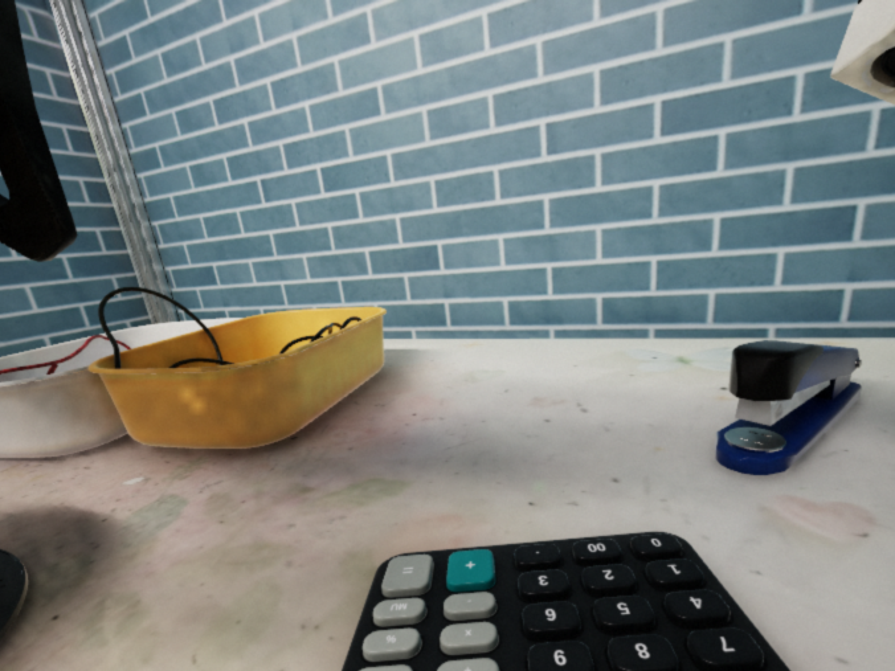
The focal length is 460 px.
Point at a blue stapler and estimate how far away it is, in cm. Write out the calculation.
Position in the image: (797, 383)
Edge pixels: (782, 472), (795, 343)
Size in pixels = √((795 - 782)² + (472 - 343)²) = 130 px
Actual size ≈ 6.7 cm
Distance = focal length × actual size / size in pixels = 460 × 6.7 / 130 = 23.7 cm
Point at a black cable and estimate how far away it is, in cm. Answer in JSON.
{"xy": [109, 335], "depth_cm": 35.4}
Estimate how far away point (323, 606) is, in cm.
17.6
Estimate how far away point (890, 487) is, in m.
0.213
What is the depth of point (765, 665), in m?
0.118
